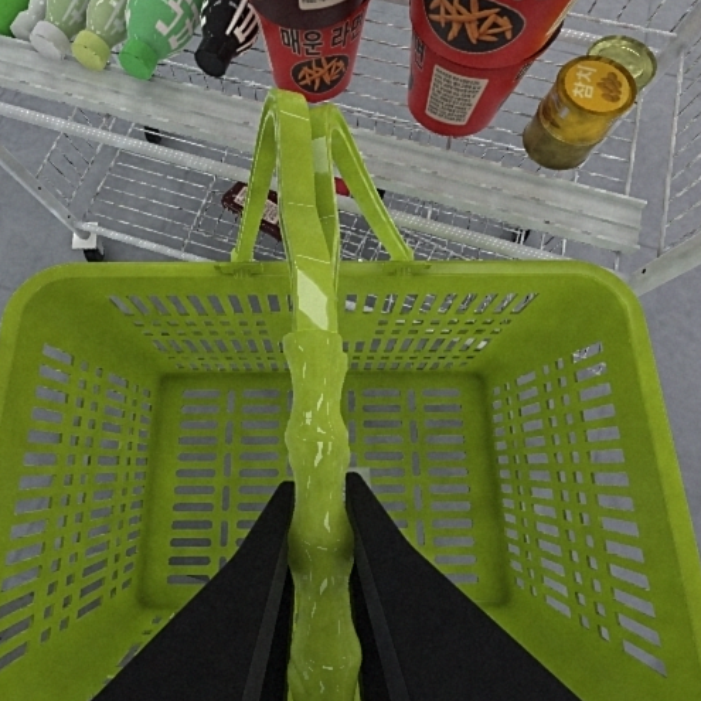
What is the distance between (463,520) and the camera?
0.699 metres

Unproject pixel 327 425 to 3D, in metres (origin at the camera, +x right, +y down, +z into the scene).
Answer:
(-0.005, 0.014, 0.089)

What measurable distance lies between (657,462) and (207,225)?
731mm

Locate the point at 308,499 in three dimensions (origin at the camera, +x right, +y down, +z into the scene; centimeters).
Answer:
(-0.8, 2.8, 8.7)

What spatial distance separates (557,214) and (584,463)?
218 millimetres

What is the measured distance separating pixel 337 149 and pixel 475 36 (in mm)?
223

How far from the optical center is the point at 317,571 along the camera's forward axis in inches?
3.30

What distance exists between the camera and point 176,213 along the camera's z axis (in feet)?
2.566

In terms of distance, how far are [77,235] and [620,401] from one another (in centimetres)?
75.7

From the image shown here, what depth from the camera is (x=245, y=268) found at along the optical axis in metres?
0.238

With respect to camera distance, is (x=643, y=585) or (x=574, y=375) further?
(x=643, y=585)

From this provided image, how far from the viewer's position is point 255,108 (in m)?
0.407

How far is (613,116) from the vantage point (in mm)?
355

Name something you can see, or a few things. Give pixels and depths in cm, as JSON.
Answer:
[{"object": "snack rack", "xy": [679, 261], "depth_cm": 34.4}, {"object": "green basket", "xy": [289, 139], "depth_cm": 11.2}]

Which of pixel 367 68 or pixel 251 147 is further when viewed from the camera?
pixel 367 68

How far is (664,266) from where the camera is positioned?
1.171ft

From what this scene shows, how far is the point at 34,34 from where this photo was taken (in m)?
0.382
